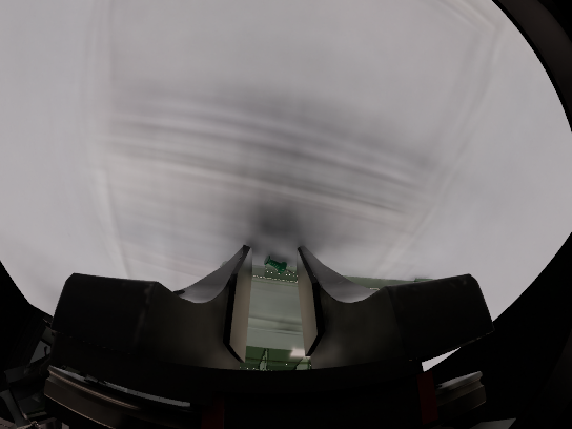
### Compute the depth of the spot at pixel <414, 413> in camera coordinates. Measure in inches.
roughly 0.8 inches

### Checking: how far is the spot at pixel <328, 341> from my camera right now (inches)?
roughly 2.8 inches

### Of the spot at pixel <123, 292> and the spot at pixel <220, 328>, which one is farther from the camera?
the spot at pixel <220, 328>

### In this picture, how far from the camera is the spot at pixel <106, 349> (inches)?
roughly 0.9 inches

